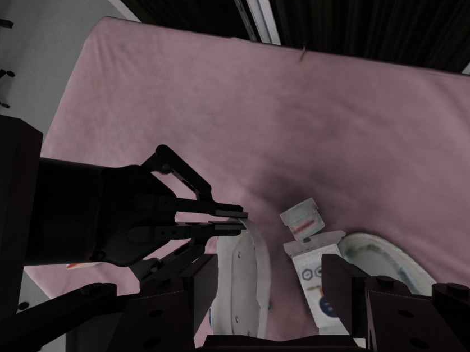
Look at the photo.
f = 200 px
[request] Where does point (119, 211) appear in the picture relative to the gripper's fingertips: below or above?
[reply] In the picture, point (119, 211) is above the gripper's fingertips.
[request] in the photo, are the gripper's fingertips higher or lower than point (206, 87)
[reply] In the photo, the gripper's fingertips appear lower than point (206, 87).
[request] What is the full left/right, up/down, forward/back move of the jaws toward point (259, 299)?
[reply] Looks like 0.3 in to the left, 1.9 in down and 2.8 in forward.
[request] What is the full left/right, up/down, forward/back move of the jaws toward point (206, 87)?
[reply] Looks like 4.8 in to the left, 10.9 in up and 12.2 in forward.
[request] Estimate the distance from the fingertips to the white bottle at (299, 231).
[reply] That's about 7.1 in.
